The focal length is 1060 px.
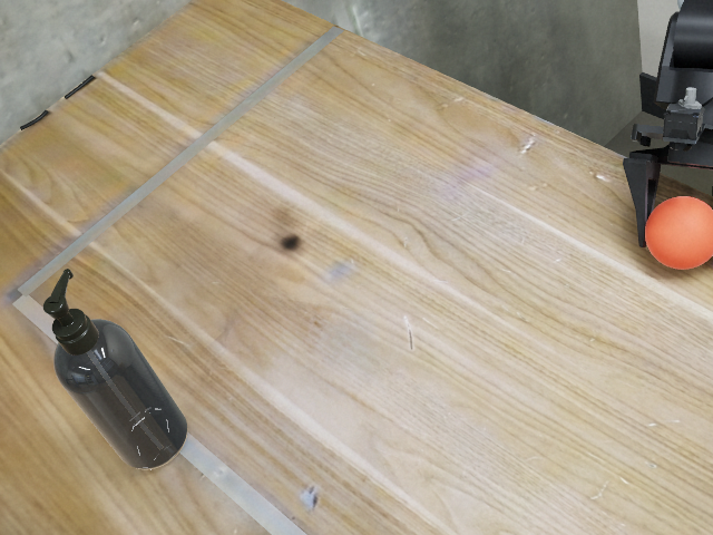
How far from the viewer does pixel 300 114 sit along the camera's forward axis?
1170 millimetres

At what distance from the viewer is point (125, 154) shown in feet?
3.936

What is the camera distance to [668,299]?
89.8 cm

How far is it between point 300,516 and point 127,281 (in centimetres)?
34.1

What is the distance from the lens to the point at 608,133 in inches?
87.41

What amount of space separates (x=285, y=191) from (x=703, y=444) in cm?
49.2

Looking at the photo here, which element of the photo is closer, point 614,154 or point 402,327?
point 402,327

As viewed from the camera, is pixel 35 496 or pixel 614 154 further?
pixel 614 154

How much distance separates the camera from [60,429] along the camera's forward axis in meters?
0.968

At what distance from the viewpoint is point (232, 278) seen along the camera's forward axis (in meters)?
1.037

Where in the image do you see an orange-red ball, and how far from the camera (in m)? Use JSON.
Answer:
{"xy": [665, 229], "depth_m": 0.877}

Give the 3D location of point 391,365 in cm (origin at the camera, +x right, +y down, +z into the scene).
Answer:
(3.0, 8.5, 92.4)

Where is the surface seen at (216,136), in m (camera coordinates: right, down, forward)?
(-0.155, -0.145, 1.181)

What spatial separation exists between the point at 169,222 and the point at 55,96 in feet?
0.986

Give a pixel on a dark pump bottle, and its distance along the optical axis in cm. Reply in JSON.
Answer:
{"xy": [133, 426], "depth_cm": 86.1}

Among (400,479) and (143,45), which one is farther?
(143,45)

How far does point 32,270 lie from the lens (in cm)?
111.4

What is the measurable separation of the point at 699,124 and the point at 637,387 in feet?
0.695

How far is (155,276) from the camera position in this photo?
106.4 cm
